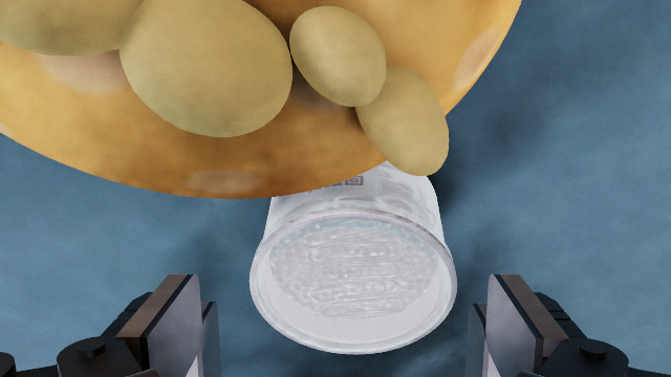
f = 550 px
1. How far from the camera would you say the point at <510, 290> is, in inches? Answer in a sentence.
In camera coordinates, the point at <510, 290> has a depth of 5.2 inches.
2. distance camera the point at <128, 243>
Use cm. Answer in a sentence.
From the lens, the point at <128, 243> is about 20.3 centimeters away.
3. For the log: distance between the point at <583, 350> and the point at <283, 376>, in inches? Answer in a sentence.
Measured point to point, the point at <583, 350> and the point at <283, 376> are 7.0 inches apart.
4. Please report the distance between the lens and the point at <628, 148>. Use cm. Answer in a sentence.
The estimated depth of the point at <628, 148> from the camera is 16.9 centimeters.
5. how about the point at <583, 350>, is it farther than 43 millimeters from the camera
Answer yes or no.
yes
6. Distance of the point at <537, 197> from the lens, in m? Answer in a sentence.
From the viewpoint of this photo, the point at <537, 197> is 0.183 meters away.
